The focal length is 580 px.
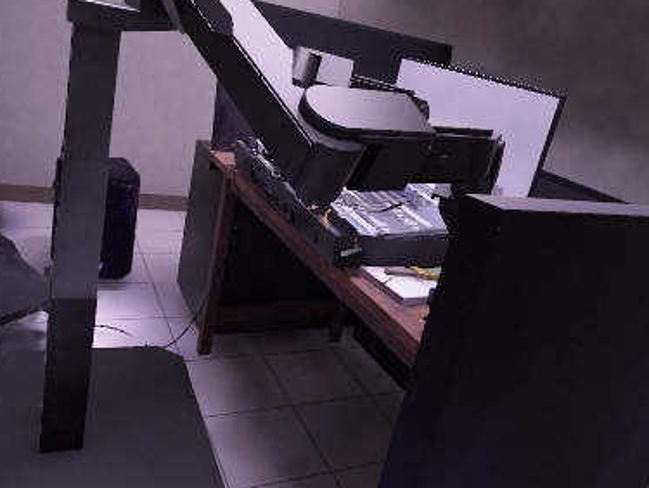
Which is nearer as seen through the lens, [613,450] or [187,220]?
[613,450]

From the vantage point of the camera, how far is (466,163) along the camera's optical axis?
76.8cm

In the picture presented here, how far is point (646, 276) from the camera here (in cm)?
81.3

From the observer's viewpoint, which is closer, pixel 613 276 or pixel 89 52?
pixel 613 276

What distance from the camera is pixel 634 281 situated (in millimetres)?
804

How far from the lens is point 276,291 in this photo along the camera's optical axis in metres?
2.164

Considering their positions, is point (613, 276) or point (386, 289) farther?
point (386, 289)

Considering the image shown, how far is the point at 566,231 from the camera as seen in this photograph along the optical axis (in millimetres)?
688

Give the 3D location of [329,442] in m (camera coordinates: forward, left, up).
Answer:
(1.773, -0.016, -0.594)

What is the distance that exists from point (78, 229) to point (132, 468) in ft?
1.680

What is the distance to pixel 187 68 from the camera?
3050 millimetres

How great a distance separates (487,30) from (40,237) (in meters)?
2.125

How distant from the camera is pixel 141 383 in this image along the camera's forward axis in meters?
1.457

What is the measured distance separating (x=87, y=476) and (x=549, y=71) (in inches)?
67.14

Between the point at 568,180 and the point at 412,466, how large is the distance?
40.12 inches

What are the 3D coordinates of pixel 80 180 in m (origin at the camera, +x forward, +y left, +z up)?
(1.003, 0.423, 0.111)

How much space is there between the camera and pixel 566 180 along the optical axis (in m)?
1.504
